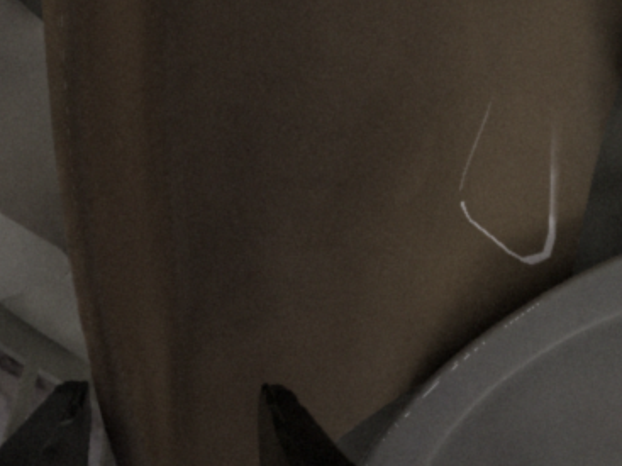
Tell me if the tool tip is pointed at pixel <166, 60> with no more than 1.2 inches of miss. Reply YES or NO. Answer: NO.
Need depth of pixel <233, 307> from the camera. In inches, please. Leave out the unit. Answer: 7.2
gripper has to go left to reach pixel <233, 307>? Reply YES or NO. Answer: NO.
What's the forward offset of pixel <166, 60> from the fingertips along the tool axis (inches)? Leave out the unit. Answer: 1.3
